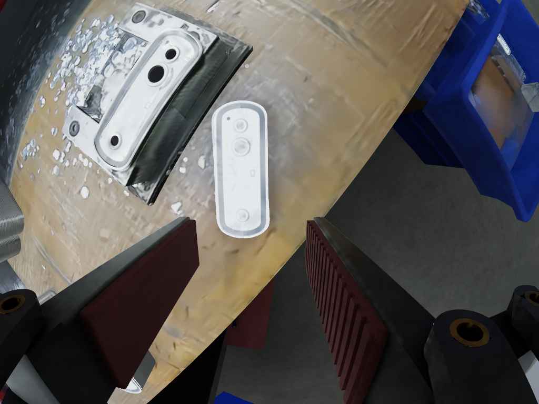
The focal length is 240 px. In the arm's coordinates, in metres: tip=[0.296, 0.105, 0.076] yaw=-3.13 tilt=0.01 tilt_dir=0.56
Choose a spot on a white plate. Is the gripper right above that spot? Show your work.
White plate: pixel (243, 180)
Spot straight below the gripper: (259, 207)
Offset right in the image: about -0.012 m
Offset up in the image: about 0.019 m
Image right, in the arm's axes = (cos(yaw), sin(yaw)) = (cos(-3.13), sin(-3.13)) = (-1.000, -0.012)
Image up, in the arm's axes = (-sin(yaw), cos(yaw)) = (0.012, -1.000)
Move = offset right * image right + offset up * image up = -0.012 * (-1.000, -0.012) + 0.019 * (0.012, -1.000) = (0.012, -0.019) m
New position = tip + move = (0.296, 0.105) + (0.012, -0.019) = (0.308, 0.086) m
Length of the move = sqrt(0.012^2 + (-0.019)^2) = 0.022 m
Lined up (within 0.02 m)? 0.022 >= 0.02, so no
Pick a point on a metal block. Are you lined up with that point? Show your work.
Metal block: pixel (148, 99)
Spot straight below the gripper: (259, 207)
Offset right in the image: about -0.066 m
Offset up in the image: about 0.074 m
Image right, in the arm's axes = (cos(yaw), sin(yaw)) = (cos(-3.13), sin(-3.13)) = (-1.000, -0.012)
Image up, in the arm's axes = (-sin(yaw), cos(yaw)) = (0.012, -1.000)
Move = offset right * image right + offset up * image up = -0.066 * (-1.000, -0.012) + 0.074 * (0.012, -1.000) = (0.067, -0.073) m
New position = tip + move = (0.296, 0.105) + (0.067, -0.073) = (0.363, 0.032) m
Length of the move = sqrt(0.067^2 + (-0.073)^2) = 0.099 m
Lined up (within 0.02 m)? 0.099 >= 0.02, so no
